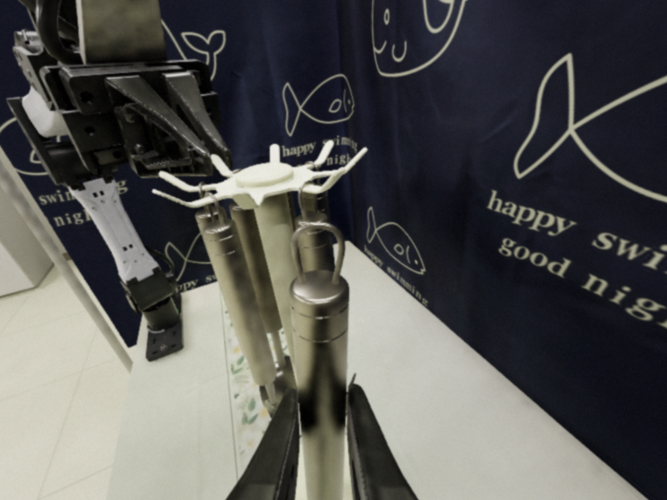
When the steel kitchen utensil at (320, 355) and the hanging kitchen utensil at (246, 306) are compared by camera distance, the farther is the hanging kitchen utensil.
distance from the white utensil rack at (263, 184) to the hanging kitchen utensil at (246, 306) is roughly 6.2 cm
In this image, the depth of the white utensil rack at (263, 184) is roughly 12.5 cm.
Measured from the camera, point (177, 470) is 39.1 cm away.
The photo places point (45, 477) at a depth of 103.4 cm.
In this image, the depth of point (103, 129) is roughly 17.6 cm.
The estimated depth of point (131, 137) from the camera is 17.7 cm.
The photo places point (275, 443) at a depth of 7.0 cm.
